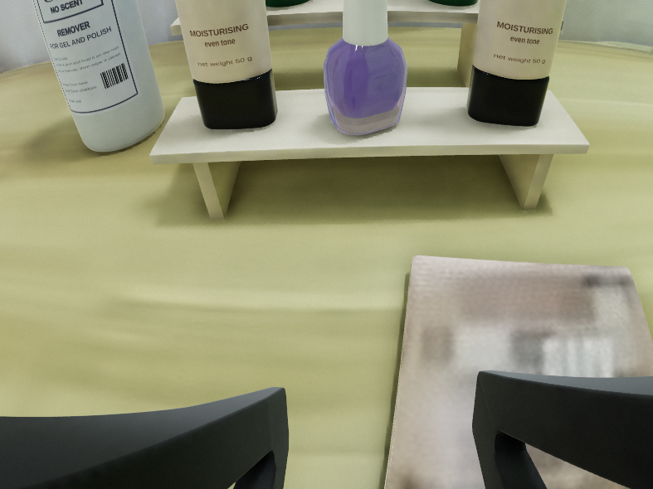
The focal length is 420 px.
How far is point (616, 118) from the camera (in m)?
0.264
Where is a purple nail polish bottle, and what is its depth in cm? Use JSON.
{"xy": [366, 101], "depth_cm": 15.9}
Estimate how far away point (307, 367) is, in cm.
14.0
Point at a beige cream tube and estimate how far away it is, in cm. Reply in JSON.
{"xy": [218, 37], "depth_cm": 14.6}
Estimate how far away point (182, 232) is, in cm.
18.8
